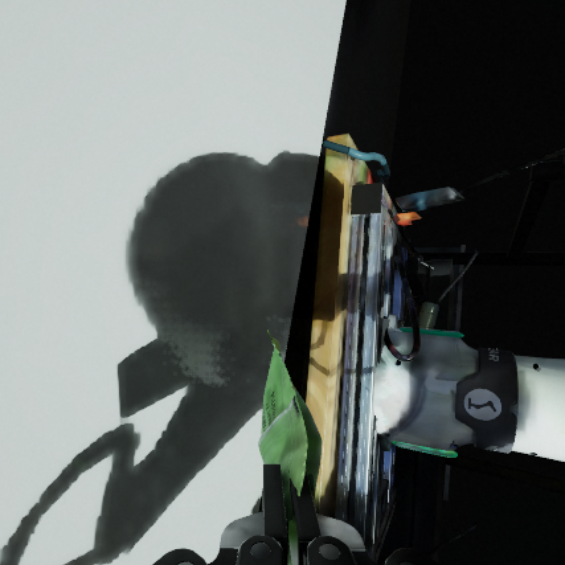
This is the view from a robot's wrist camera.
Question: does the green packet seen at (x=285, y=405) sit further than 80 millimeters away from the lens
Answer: Yes.

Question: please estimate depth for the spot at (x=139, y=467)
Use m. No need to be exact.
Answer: About 0.16 meters.

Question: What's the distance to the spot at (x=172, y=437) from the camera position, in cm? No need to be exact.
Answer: About 18 centimeters.

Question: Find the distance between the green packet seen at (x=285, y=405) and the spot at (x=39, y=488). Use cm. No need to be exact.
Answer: About 10 centimeters.

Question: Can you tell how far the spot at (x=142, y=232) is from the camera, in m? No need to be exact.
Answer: About 0.16 meters.

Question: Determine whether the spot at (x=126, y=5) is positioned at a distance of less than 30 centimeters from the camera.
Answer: Yes.

